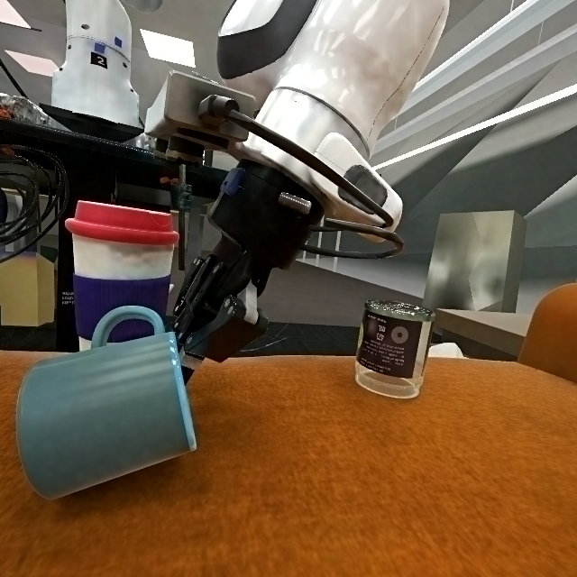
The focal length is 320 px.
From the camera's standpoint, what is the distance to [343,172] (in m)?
0.202

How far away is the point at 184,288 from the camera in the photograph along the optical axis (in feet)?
0.915

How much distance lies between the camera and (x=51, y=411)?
0.166 m

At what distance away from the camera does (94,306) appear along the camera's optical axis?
0.911ft

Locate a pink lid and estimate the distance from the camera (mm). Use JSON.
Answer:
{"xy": [128, 223], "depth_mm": 270}

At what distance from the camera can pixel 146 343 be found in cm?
20.4

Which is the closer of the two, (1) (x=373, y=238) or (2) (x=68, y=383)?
(2) (x=68, y=383)

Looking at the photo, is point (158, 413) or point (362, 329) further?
point (362, 329)

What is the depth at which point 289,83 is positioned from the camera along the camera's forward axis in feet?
0.672

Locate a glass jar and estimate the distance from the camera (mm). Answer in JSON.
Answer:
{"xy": [392, 349], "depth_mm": 361}

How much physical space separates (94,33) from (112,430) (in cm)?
73.4

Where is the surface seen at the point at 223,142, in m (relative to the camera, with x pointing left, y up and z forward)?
(0.032, 0.071, 0.154)

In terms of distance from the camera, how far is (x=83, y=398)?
0.172m

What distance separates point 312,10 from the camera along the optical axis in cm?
21.6

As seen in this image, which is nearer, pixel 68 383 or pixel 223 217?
pixel 68 383

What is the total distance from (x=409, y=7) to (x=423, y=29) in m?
0.016

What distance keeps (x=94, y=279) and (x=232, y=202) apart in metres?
0.150

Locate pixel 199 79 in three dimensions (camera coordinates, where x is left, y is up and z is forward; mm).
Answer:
(37, 87, 133)

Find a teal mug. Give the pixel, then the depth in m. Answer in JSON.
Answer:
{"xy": [87, 443], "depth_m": 0.168}

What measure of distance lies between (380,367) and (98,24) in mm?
768
